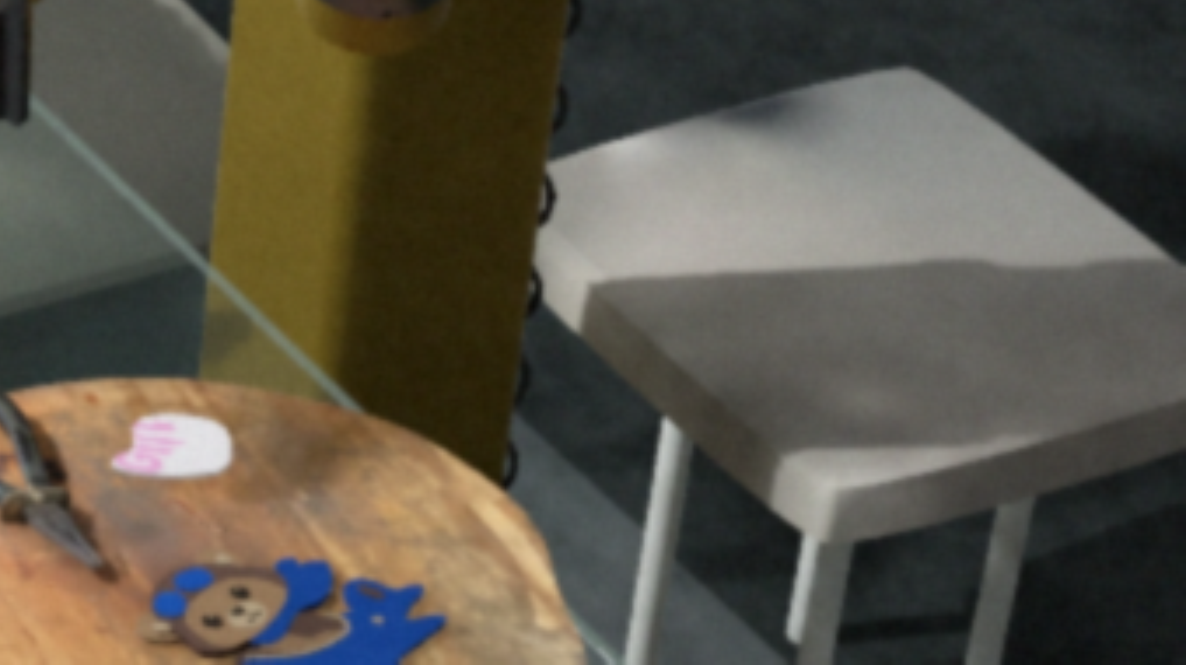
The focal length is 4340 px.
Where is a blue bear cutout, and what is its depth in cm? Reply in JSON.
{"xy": [218, 586], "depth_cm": 202.6}
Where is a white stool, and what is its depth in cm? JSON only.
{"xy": [960, 369], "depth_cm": 293.5}
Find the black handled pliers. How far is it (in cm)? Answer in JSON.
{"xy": [54, 523], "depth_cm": 204.7}
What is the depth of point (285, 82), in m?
2.707
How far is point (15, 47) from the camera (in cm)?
226.2
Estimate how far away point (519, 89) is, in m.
2.703
